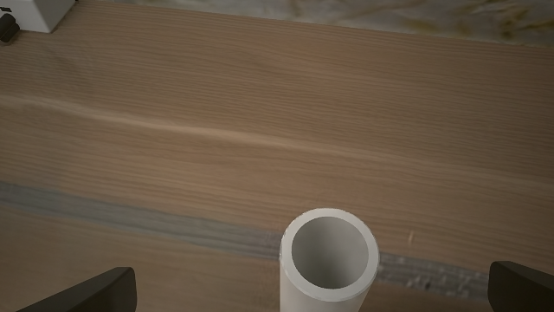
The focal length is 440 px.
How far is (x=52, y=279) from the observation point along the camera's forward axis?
1.048 ft

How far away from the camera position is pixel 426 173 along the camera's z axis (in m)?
0.360

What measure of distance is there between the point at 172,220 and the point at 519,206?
26.7cm

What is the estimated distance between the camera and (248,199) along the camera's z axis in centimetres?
35.3

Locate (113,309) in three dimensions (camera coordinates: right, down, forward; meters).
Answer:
(-0.034, 0.032, 0.093)

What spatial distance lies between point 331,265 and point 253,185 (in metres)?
0.214

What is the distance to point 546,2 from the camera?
0.397 m

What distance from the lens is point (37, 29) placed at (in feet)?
1.605

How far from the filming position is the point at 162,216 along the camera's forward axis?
1.138ft

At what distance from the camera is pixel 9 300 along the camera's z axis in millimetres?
311

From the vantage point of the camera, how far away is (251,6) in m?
0.487

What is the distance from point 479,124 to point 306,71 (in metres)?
0.166

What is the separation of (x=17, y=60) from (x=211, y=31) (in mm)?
206

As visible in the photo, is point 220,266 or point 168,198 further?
point 168,198

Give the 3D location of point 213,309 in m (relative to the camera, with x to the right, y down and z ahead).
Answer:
(-0.043, 0.104, 0.301)

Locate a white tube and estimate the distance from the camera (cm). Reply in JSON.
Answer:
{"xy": [322, 238], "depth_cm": 13.5}

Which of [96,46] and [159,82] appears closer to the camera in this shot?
[159,82]

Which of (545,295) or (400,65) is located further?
(400,65)
